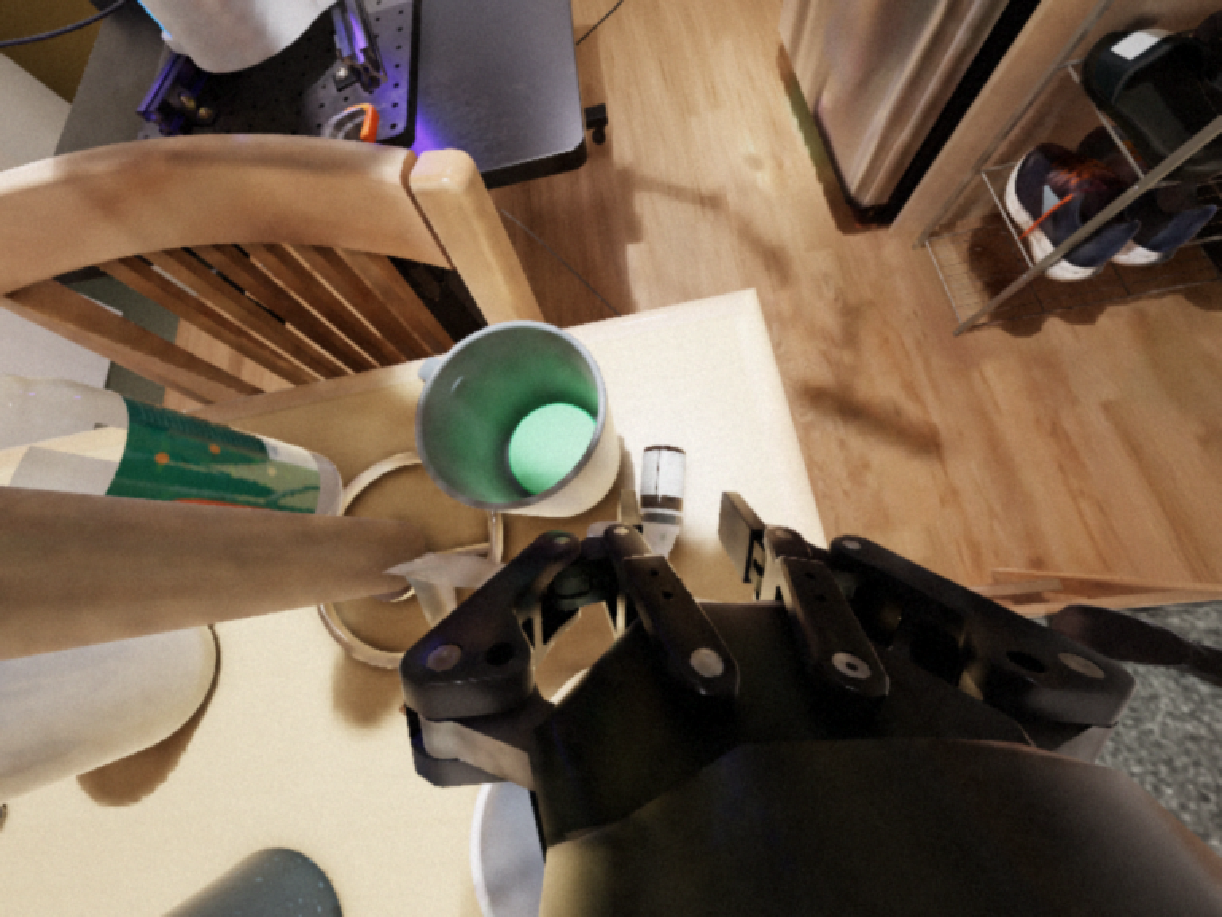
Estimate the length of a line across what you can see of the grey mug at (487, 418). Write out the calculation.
Physical span ~ 9.0 cm
Opposite edges: (415, 418), (612, 418)
Span in pixels = 612 - 415 = 197 px
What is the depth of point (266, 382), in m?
1.307
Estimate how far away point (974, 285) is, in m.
1.019
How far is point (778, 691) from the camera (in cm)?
6.8
